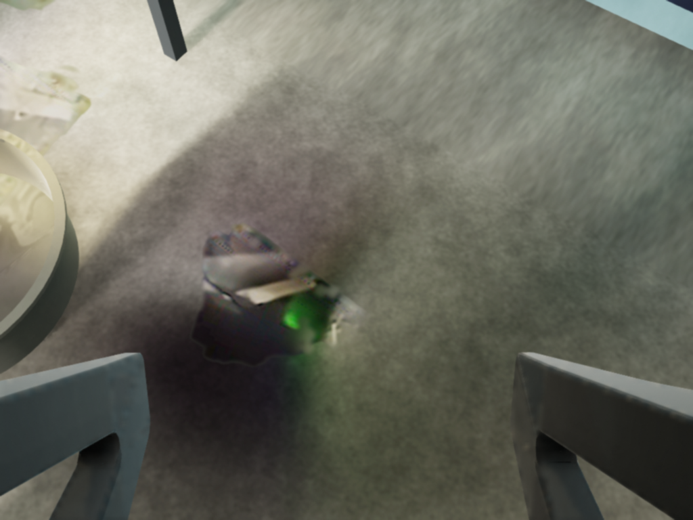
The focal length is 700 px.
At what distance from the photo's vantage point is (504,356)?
1023mm

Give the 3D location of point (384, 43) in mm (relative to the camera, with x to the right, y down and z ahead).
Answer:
(70, -401, 1302)

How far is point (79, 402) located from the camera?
8.7cm

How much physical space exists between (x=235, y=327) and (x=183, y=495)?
0.24 metres

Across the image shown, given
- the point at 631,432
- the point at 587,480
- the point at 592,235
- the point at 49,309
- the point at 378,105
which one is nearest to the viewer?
the point at 631,432

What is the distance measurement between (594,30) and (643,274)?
510 millimetres

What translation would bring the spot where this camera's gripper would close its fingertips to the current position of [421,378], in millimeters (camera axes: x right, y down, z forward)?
(110, 149, 893)

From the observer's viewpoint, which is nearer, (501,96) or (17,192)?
(17,192)

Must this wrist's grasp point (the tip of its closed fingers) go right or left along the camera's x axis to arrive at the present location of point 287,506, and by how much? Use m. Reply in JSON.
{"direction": "left", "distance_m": 0.075}

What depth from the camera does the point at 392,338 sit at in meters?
1.04

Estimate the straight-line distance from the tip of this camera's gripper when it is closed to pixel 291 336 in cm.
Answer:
93.1

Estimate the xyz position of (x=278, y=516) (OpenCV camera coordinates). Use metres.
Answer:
(-0.089, 0.337, 0.922)

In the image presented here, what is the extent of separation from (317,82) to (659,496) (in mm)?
1245

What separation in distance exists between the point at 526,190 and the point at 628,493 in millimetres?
484

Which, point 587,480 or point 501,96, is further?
point 501,96

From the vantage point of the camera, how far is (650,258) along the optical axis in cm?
109.7

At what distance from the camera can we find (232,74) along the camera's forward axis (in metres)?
1.27

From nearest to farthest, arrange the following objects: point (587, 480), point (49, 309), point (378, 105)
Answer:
1. point (587, 480)
2. point (49, 309)
3. point (378, 105)

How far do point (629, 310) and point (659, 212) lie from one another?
18.9 centimetres

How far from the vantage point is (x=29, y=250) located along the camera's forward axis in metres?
1.09

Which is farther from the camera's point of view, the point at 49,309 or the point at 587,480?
the point at 49,309

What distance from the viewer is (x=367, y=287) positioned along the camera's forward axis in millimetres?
1074

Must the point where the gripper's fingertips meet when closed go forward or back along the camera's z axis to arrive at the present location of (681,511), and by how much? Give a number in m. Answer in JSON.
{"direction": "back", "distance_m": 0.053}

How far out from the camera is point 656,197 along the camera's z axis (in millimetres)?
1149

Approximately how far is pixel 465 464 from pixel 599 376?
3.010ft

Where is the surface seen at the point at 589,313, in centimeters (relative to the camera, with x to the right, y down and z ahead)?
(36.5, 8.0, 105.5)

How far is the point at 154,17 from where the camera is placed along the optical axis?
1206 millimetres
